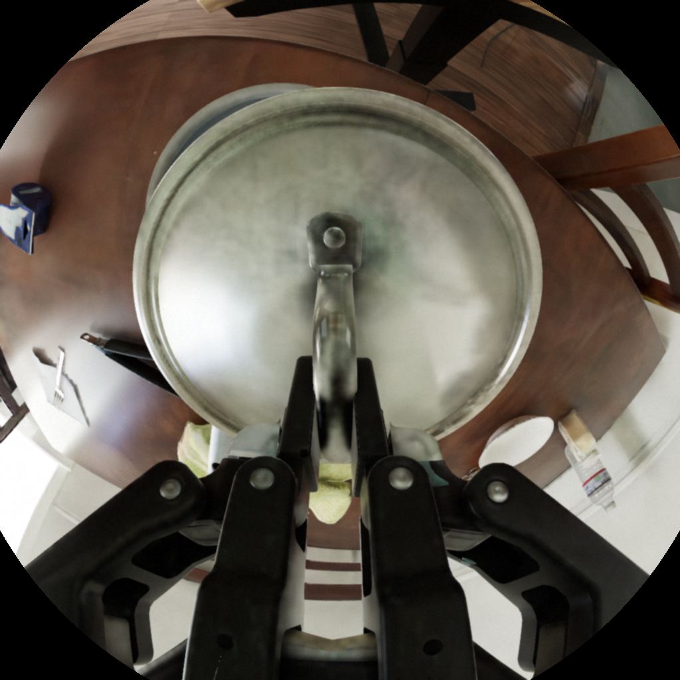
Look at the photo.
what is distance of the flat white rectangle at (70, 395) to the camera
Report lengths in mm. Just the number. 318
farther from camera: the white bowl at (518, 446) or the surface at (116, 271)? white bowl at (518, 446)
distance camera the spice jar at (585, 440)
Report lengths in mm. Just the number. 293
